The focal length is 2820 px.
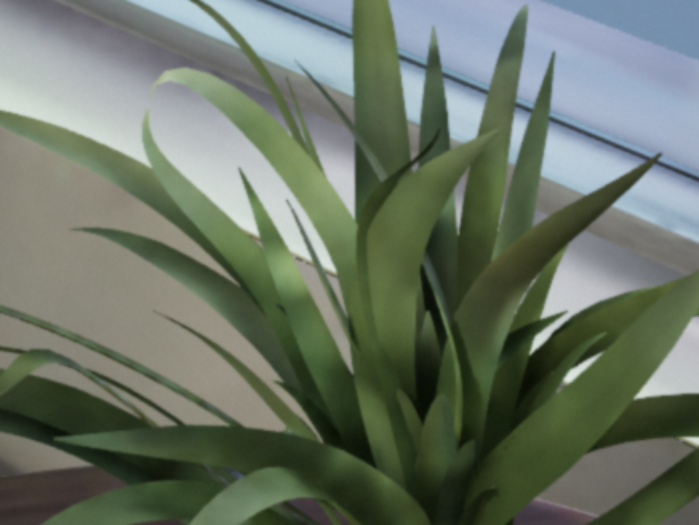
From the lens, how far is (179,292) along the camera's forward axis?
1.802 meters

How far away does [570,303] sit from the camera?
5.380ft

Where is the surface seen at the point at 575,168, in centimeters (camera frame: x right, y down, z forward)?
(13.6, -5.7, 170.4)

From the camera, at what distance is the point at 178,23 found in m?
1.872

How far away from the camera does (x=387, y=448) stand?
91.0 centimetres

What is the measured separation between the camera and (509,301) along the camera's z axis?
2.811 ft

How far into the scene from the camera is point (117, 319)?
1.869 meters

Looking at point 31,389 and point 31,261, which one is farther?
point 31,261

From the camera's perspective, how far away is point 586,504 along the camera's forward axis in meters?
1.623

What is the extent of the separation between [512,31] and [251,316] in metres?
0.160

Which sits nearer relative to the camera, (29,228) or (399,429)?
(399,429)

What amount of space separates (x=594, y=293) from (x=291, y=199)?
21.1 cm

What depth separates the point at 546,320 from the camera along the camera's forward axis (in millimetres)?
871

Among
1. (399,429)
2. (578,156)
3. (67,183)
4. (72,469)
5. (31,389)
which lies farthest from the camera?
(67,183)

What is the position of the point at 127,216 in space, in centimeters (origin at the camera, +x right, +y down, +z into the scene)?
(-14.2, -2.9, 180.1)

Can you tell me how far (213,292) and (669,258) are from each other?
62.5cm

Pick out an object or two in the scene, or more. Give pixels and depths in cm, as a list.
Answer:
- potted green plant (392,450): 90.9 cm

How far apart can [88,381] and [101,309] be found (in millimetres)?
77
